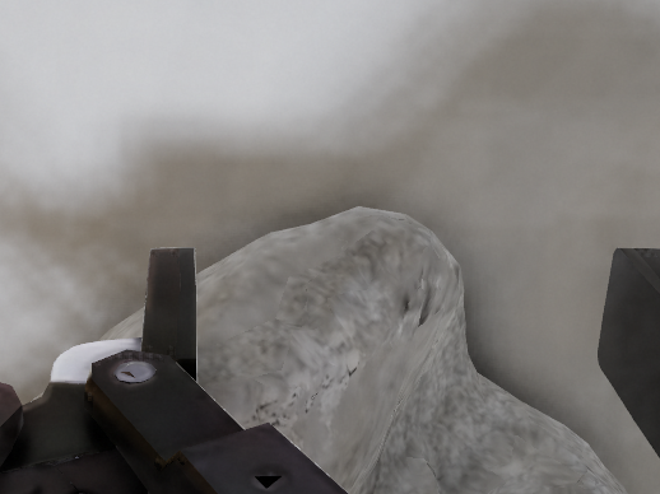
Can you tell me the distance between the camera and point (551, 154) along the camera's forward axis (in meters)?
0.24

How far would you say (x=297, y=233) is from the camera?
0.666 feet

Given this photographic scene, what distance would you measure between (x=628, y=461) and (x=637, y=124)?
3.11 inches

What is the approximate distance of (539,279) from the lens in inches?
9.68

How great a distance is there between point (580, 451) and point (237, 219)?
3.43 inches

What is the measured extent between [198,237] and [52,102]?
43 millimetres

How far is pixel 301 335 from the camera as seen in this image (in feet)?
0.59

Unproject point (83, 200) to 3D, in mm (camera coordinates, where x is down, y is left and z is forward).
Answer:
(-10, 54, 225)

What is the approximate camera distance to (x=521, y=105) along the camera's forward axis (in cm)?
24.0

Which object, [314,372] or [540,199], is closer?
[314,372]

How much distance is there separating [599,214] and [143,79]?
108mm

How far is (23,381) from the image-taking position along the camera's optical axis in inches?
8.98

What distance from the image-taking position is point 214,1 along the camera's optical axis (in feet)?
0.74

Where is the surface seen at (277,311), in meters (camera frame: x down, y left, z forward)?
(0.011, 0.009, 0.182)

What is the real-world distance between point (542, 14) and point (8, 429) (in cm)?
16.7

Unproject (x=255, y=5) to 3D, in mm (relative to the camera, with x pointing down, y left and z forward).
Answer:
(-53, 16, 227)

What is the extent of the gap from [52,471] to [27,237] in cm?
12.0

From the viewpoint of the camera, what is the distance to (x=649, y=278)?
15.8 cm

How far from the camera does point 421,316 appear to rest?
201 mm
